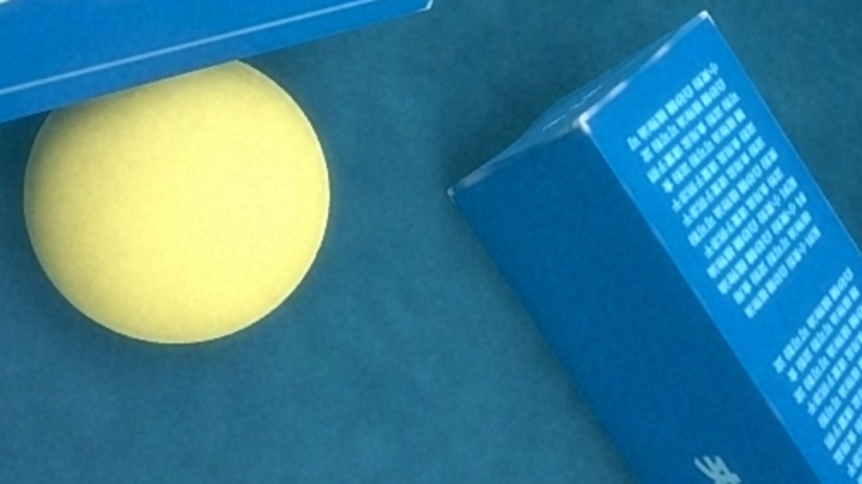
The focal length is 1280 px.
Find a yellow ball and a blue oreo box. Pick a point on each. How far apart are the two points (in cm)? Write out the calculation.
Yellow ball: at (194, 199), depth ≈ 19.4 cm
Blue oreo box: at (819, 409), depth ≈ 24.7 cm
Difference across the image ≈ 11.5 cm
Depth difference = 24.7 - 19.4 = 5.3 cm
Total distance = √(difference across the image² + depth difference²) = √(11.5² + 5.3²) = 12.7 cm
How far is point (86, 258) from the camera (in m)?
0.196
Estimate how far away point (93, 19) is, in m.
0.182
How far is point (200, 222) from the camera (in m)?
0.195
